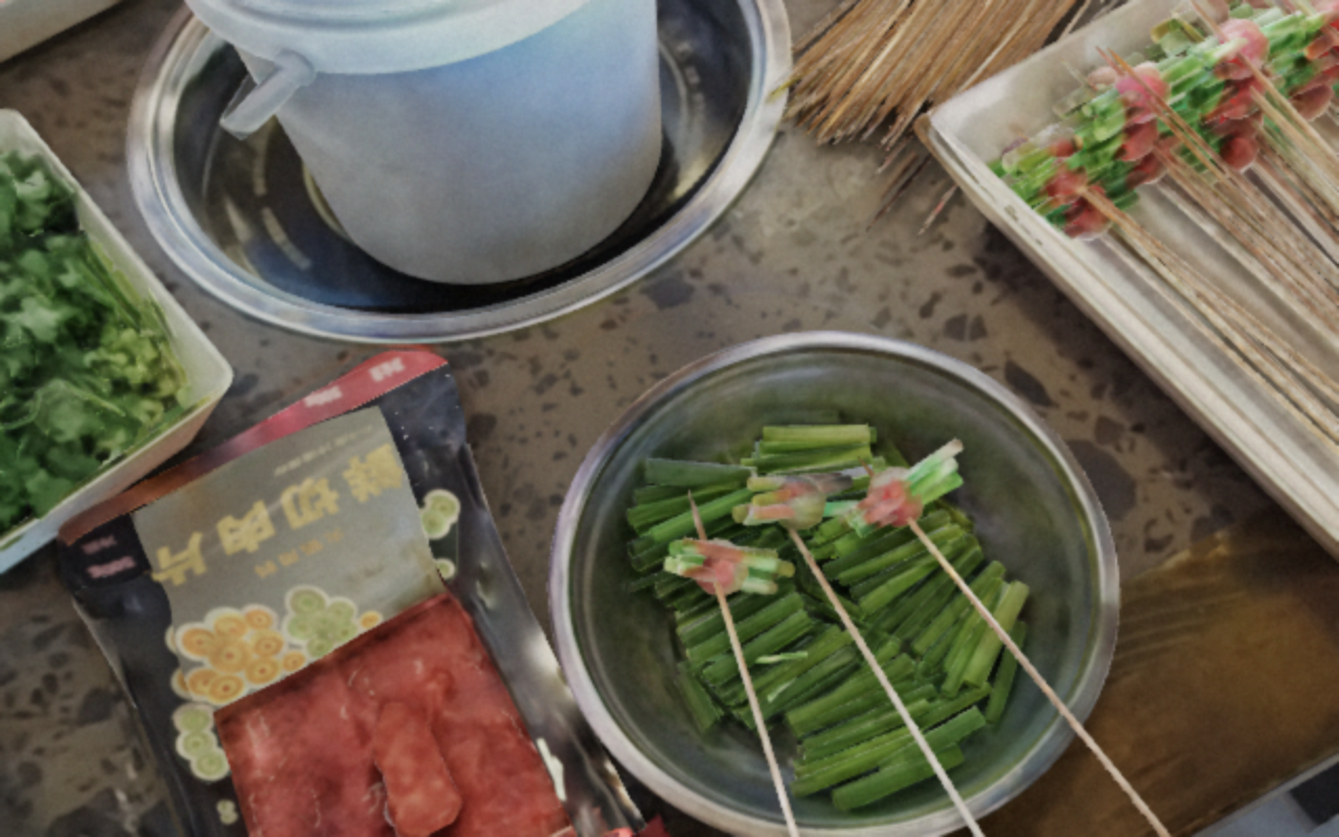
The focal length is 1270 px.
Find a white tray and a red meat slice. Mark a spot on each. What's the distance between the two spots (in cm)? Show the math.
White tray: at (1218, 425), depth: about 52.1 cm
Red meat slice: at (411, 812), depth: about 49.7 cm
Difference in the image plane: about 36.1 cm
Depth difference = 52.1 - 49.7 = 2.4 cm
Distance = sqrt(difference in the image plane^2 + depth difference^2) = sqrt(36.1^2 + 2.4^2) = 36.2 cm
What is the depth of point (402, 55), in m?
0.556
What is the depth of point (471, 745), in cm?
50.9
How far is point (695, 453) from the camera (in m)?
0.575
